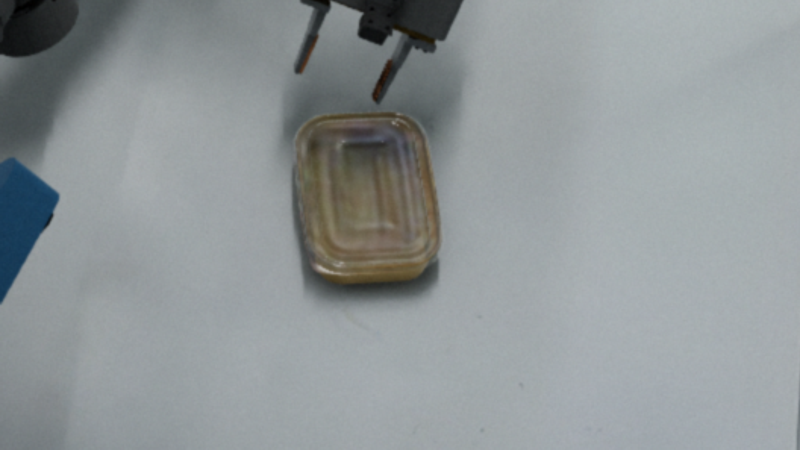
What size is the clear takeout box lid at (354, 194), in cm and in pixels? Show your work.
Physical span ≈ 12.5 cm
Opposite edges: (298, 201), (436, 184)
Span in the image = √((436 − 298)² + (201 − 184)²) = 139 px
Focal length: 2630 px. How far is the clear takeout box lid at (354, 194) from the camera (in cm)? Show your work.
Depth = focal length × physical span / span in the image = 2630 × 12.5 / 139 = 236.5 cm
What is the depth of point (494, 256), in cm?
236.3
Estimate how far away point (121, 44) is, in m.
2.437
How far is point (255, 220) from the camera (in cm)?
235.0
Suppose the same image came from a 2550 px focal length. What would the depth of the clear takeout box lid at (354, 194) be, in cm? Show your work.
Depth = focal length × physical span / span in the image = 2550 × 12.5 / 139 = 229.3 cm
